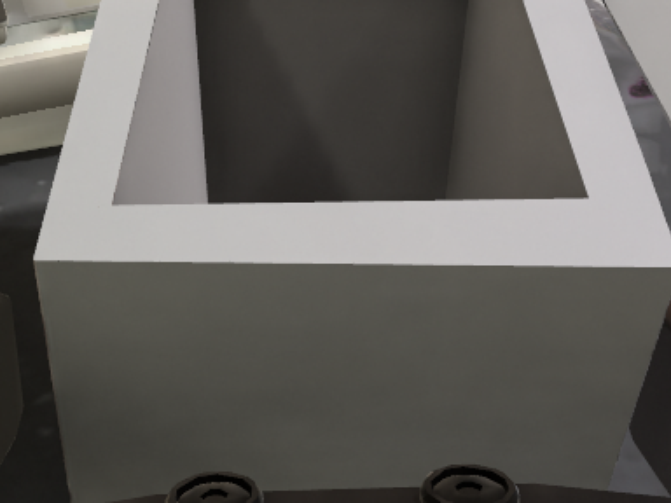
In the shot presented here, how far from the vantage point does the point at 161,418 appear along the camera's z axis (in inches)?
3.77

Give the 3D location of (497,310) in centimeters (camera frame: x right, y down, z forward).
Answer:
(1.4, 0.5, 8.7)

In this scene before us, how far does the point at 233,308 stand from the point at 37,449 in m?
0.081

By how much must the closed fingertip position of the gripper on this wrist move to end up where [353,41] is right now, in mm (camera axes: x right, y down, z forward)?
(4, -45, 41)

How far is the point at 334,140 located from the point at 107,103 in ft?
0.243

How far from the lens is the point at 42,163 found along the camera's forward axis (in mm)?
213

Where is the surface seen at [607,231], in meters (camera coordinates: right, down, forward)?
(0.023, -0.002, 0.087)

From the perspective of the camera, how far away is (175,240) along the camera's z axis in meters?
0.086

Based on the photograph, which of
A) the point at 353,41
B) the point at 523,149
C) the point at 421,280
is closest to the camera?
the point at 421,280

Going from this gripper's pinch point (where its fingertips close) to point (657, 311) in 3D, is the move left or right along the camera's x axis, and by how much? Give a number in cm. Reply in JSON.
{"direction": "right", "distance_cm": 2.8}

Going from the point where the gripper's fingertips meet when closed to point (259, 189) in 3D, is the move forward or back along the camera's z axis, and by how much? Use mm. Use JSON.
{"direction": "forward", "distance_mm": 59}

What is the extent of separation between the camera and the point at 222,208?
89mm

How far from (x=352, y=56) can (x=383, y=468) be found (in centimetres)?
8.1

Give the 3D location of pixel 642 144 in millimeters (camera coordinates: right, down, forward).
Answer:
(65, -23, 223)

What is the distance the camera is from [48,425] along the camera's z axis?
0.521ft

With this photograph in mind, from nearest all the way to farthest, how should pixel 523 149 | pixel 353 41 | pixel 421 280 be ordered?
pixel 421 280
pixel 523 149
pixel 353 41

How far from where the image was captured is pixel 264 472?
0.100 metres

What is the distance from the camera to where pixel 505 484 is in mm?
64

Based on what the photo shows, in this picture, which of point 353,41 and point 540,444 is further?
point 353,41

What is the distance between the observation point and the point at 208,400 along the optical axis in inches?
3.71

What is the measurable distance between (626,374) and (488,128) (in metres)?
0.055

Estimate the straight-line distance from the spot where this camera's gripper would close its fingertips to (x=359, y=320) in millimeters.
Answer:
33

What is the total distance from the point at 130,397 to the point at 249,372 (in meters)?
0.012

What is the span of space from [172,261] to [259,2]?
3.22 inches

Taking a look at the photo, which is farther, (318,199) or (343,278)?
(318,199)

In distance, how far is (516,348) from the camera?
0.090 meters
